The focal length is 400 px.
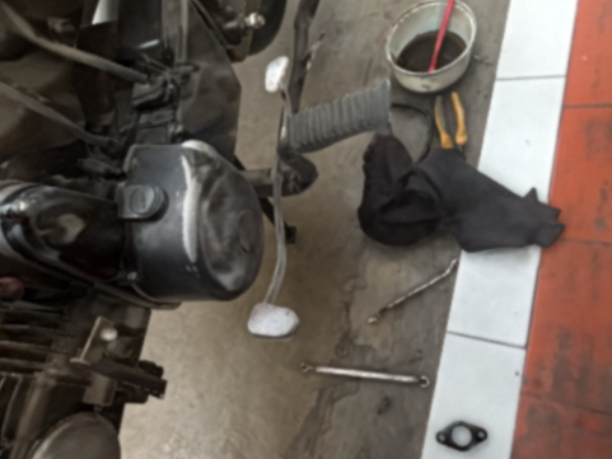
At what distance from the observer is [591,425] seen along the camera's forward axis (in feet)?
1.368

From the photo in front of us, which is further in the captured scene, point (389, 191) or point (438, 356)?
point (389, 191)

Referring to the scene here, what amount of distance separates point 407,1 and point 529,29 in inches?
10.42

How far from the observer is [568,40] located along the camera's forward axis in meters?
0.616

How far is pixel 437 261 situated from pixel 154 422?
549mm

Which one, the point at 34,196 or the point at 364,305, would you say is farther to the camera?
the point at 364,305

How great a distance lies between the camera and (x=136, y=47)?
37.9 centimetres

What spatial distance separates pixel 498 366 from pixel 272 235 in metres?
0.429

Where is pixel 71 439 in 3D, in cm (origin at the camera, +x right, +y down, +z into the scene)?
(-16.4, 15.4, 28.8)

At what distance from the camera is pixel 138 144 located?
14.10 inches

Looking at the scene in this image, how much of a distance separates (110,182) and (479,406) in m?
0.476

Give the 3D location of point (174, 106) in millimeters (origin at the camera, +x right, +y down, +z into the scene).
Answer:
(-104, -97, 359)

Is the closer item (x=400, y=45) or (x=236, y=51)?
(x=236, y=51)

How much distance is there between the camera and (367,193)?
0.614 meters

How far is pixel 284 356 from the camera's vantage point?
0.643m

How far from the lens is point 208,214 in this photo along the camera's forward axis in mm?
313

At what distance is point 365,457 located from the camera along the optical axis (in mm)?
534

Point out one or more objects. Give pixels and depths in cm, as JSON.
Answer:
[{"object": "dark cloth rag", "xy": [491, 216], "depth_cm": 53.6}, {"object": "pedal", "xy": [270, 318], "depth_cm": 34.1}, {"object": "ribbed rubber footpeg", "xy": [317, 126], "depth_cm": 35.1}]
